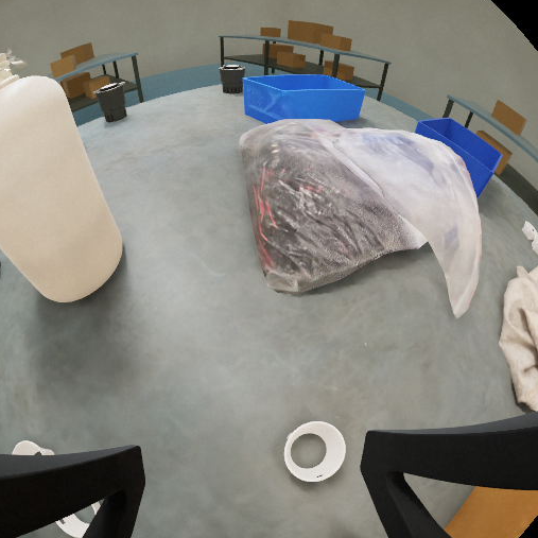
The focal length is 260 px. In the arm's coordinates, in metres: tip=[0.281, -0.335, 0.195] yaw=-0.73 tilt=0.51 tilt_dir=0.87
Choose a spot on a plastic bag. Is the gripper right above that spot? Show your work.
Plastic bag: at (329, 205)
Going straight down, the gripper lands at: (244, 451)
Error right in the image ≈ 0.074 m
Error up in the image ≈ 0.178 m
Image right, in the arm's axes = (cos(yaw), sin(yaw)) = (cos(-0.73), sin(-0.73)) = (0.745, -0.667)
Image up, in the arm's axes = (-sin(yaw), cos(yaw)) = (0.667, 0.745)
Move = error right * image right + error up * image up = 0.074 * (0.745, -0.667) + 0.178 * (0.667, 0.745) = (0.174, 0.083) m
New position = tip + move = (0.281, -0.335) + (0.174, 0.083) = (0.455, -0.252) m
Distance to move = sqrt(0.174^2 + 0.083^2) = 0.193 m
Lined up (within 0.02 m)? 0.193 >= 0.02, so no
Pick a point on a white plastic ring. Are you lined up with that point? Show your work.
White plastic ring: at (331, 439)
Going straight down, the gripper lands at: (244, 451)
Error right in the image ≈ 0.057 m
Error up in the image ≈ 0.004 m
Image right, in the arm's axes = (cos(yaw), sin(yaw)) = (cos(-0.73), sin(-0.73)) = (0.745, -0.667)
Image up, in the arm's axes = (-sin(yaw), cos(yaw)) = (0.667, 0.745)
Move = error right * image right + error up * image up = 0.057 * (0.745, -0.667) + 0.004 * (0.667, 0.745) = (0.045, -0.035) m
New position = tip + move = (0.281, -0.335) + (0.045, -0.035) = (0.326, -0.370) m
Distance to move = sqrt(0.045^2 + (-0.035)^2) = 0.057 m
Lined up (within 0.02 m)? 0.057 >= 0.02, so no
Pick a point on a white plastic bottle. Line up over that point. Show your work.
White plastic bottle: at (33, 186)
Going straight down, the gripper lands at: (244, 451)
Error right in the image ≈ -0.126 m
Error up in the image ≈ 0.123 m
Image right, in the arm's axes = (cos(yaw), sin(yaw)) = (cos(-0.73), sin(-0.73)) = (0.745, -0.667)
Image up, in the arm's axes = (-sin(yaw), cos(yaw)) = (0.667, 0.745)
Move = error right * image right + error up * image up = -0.126 * (0.745, -0.667) + 0.123 * (0.667, 0.745) = (-0.012, 0.176) m
New position = tip + move = (0.281, -0.335) + (-0.012, 0.176) = (0.269, -0.159) m
Distance to move = sqrt((-0.012)^2 + 0.176^2) = 0.176 m
Lined up to begin with (within 0.02 m)? 0.176 >= 0.02, so no
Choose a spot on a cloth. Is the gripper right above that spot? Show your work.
Cloth: at (524, 308)
Going straight down, the gripper lands at: (244, 451)
Error right in the image ≈ 0.324 m
Error up in the image ≈ 0.078 m
Image right, in the arm's axes = (cos(yaw), sin(yaw)) = (cos(-0.73), sin(-0.73)) = (0.745, -0.667)
Image up, in the arm's axes = (-sin(yaw), cos(yaw)) = (0.667, 0.745)
Move = error right * image right + error up * image up = 0.324 * (0.745, -0.667) + 0.078 * (0.667, 0.745) = (0.293, -0.158) m
New position = tip + move = (0.281, -0.335) + (0.293, -0.158) = (0.574, -0.493) m
Distance to move = sqrt(0.293^2 + (-0.158)^2) = 0.333 m
Lined up (within 0.02 m)? 0.333 >= 0.02, so no
